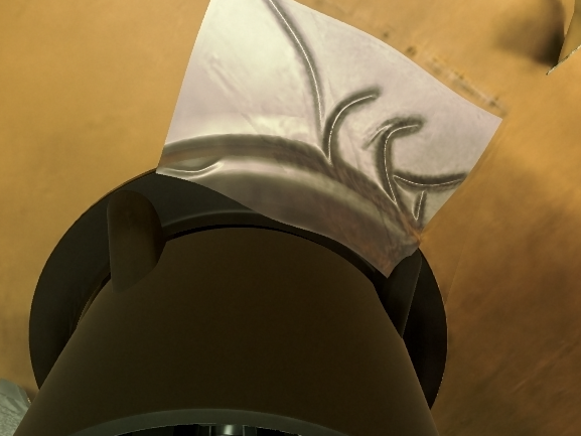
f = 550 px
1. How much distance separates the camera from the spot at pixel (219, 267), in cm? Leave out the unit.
10.3
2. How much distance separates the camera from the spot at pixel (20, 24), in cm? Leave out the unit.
11.2
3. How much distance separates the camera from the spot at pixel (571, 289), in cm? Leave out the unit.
14.3
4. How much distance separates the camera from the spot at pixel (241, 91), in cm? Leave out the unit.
12.0
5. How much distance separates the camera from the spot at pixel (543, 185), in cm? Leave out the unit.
13.2
